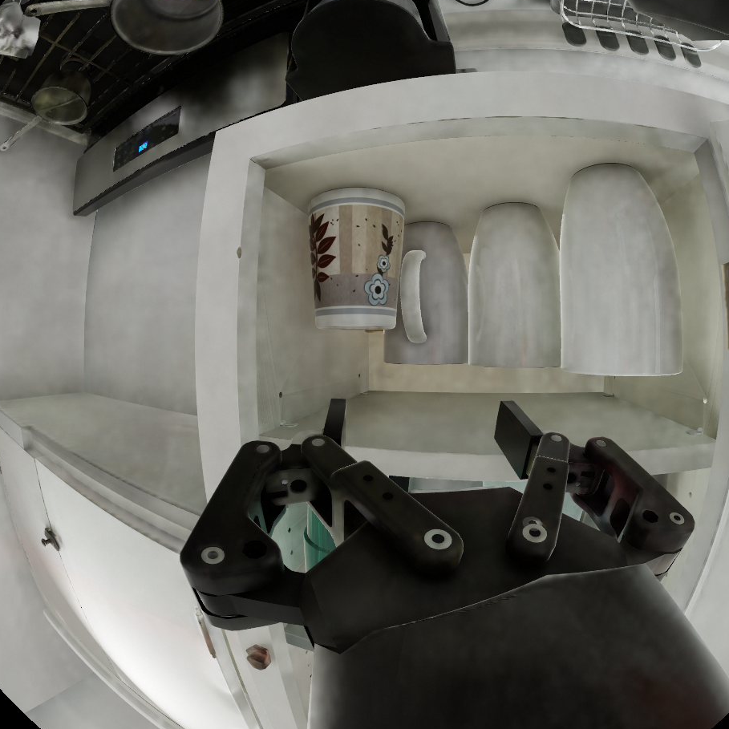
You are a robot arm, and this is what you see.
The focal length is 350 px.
<question>Which object lies further away from the lens, the white cup @ column 605, row 284 or the stove grate @ column 144, row 78?</question>
<answer>stove grate</answer>
<question>Which object lies further away from the lens, the metal saucepan @ column 158, row 20 or the surface at column 333, row 242?</question>
<answer>metal saucepan @ column 158, row 20</answer>
<question>Which object lies further away from the lens, the cabinet door @ column 25, row 506 or the surface at column 571, row 305?</question>
<answer>cabinet door @ column 25, row 506</answer>
<question>Which object lies further away from the lens, the surface at column 354, row 342 or the surface at column 226, row 247?</question>
<answer>surface at column 354, row 342</answer>
